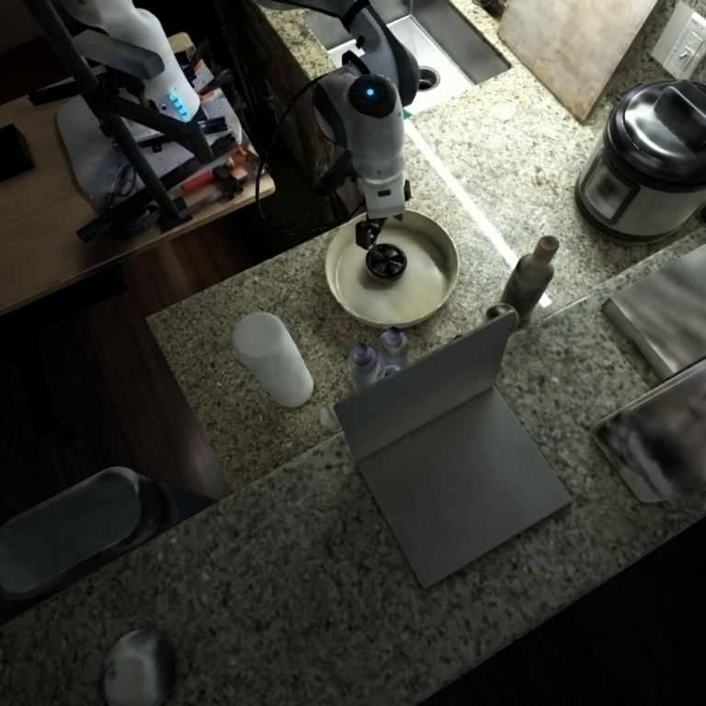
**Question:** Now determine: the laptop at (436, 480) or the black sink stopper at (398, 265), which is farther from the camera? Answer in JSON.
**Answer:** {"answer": "black sink stopper"}

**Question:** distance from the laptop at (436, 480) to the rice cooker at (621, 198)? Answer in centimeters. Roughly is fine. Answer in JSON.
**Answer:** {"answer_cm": 68}

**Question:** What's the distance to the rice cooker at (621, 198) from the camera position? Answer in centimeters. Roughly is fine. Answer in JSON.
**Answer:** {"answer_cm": 96}

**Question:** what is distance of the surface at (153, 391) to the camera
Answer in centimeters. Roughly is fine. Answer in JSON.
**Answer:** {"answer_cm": 196}

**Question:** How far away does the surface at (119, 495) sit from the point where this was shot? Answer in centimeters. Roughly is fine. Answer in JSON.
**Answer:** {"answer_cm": 116}

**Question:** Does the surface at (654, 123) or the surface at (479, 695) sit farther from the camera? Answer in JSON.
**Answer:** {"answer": "surface at (479, 695)"}

